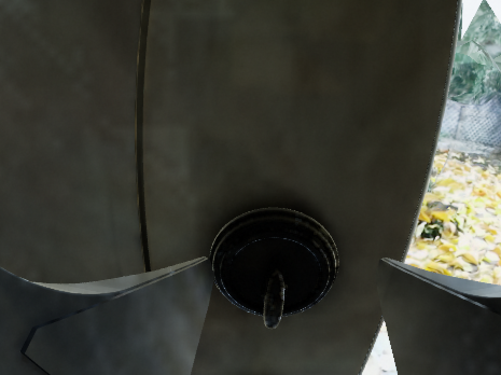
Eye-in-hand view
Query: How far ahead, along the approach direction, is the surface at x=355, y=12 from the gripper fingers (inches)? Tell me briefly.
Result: Looking down the gripper's axis, the fingertips are behind the surface at x=355, y=12 by 2.3 inches.
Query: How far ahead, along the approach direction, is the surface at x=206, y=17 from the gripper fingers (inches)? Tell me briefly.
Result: Looking down the gripper's axis, the fingertips are behind the surface at x=206, y=17 by 2.2 inches.
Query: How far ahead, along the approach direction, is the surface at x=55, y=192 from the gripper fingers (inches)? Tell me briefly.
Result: Looking down the gripper's axis, the fingertips are behind the surface at x=55, y=192 by 1.2 inches.
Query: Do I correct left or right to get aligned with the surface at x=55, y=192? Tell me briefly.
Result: For alignment with the surface at x=55, y=192, the direction of travel is left.
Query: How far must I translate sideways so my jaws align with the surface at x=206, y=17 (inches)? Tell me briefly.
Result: Measured left/right from the fingertips, the surface at x=206, y=17 sits 1.4 inches left.
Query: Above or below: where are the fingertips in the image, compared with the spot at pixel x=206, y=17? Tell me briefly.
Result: The fingertips appear below the spot at pixel x=206, y=17 in the image.
